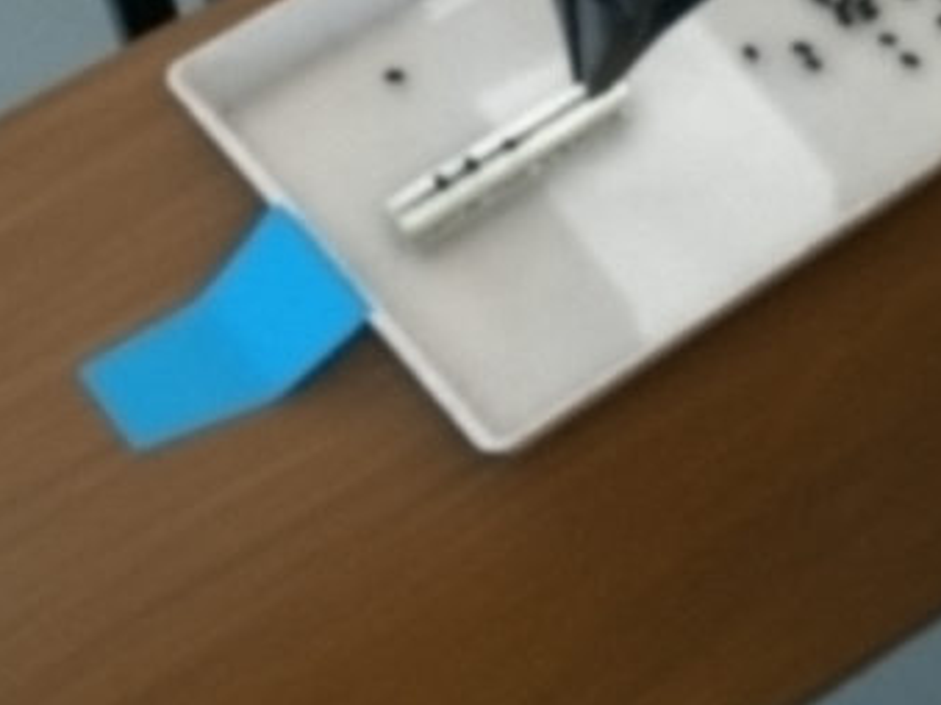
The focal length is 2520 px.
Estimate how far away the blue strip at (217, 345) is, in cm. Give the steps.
True span ≈ 11.5 cm
Opposite edges: (119, 424), (332, 255)
Span in the image = √((332 − 119)² + (424 − 255)²) = 272 px
Depth = focal length × true span / span in the image = 2520 × 11.5 / 272 = 106.5 cm
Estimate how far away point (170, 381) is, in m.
1.078
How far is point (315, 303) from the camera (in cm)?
106.7
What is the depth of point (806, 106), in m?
1.137
